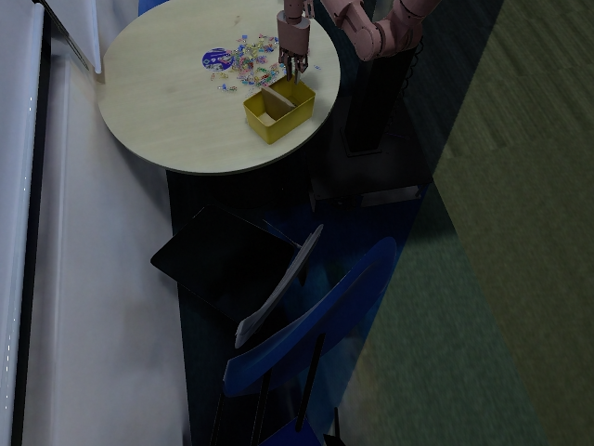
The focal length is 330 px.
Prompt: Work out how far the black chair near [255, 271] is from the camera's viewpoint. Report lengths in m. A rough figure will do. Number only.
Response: 1.2

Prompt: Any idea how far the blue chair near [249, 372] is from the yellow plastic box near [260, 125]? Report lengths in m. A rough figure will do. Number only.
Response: 0.7

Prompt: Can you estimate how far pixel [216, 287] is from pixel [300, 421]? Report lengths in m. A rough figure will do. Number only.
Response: 0.5

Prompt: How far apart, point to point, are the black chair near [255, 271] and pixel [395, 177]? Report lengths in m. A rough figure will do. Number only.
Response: 0.8

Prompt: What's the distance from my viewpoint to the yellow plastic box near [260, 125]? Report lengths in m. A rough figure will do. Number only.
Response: 1.0

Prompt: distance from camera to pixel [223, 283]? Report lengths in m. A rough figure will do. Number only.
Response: 1.2

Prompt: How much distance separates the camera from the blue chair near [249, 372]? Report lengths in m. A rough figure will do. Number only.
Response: 0.7

